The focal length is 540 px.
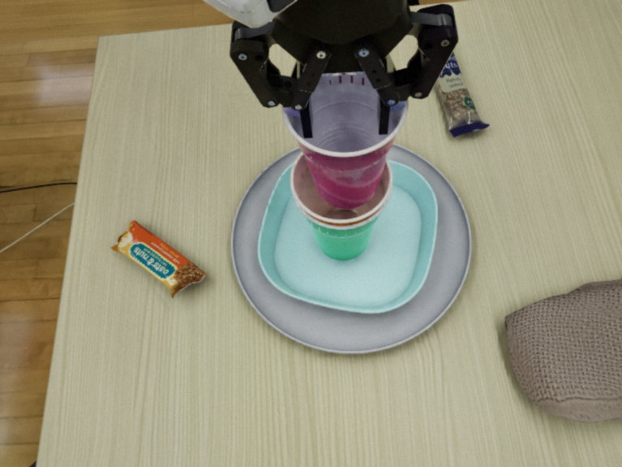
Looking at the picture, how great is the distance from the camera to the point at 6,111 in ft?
5.457

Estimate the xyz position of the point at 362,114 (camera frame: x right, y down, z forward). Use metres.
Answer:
(0.044, -0.101, 0.457)

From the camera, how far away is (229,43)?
2.474 feet

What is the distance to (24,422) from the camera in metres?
1.235

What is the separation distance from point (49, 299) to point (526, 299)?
120.4 cm

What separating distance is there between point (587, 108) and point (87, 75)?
4.973 ft

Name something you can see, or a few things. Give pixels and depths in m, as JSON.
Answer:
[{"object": "green cup", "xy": [337, 237], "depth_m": 0.511}, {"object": "orange snack bar", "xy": [167, 273], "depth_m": 0.578}]

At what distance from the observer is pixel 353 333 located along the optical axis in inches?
22.02

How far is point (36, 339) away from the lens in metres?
1.323

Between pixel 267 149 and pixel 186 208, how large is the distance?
12.3 cm

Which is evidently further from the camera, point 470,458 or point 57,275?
point 57,275

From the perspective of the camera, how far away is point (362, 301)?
1.867ft

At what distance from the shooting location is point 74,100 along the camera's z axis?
1.665m

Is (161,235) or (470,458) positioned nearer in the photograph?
(470,458)

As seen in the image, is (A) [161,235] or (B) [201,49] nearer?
(A) [161,235]

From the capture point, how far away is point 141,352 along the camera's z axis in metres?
0.568

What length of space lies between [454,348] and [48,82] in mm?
1627

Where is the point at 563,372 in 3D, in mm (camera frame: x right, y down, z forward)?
(232, 127, 495)
